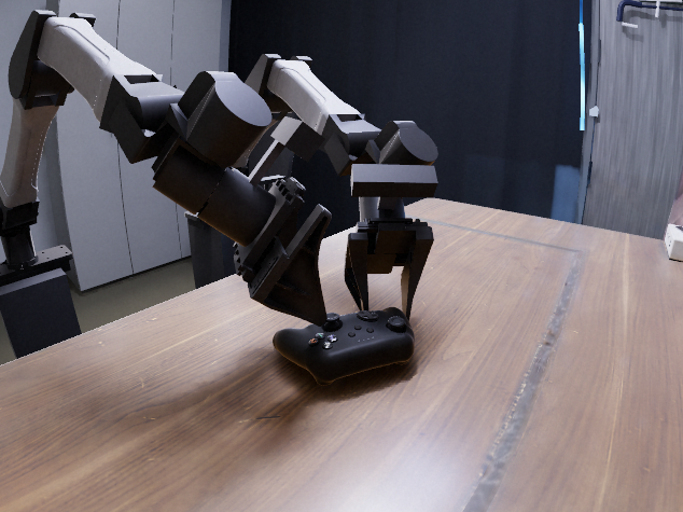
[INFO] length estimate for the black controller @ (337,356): 133 mm
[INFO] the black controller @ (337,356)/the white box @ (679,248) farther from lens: the white box
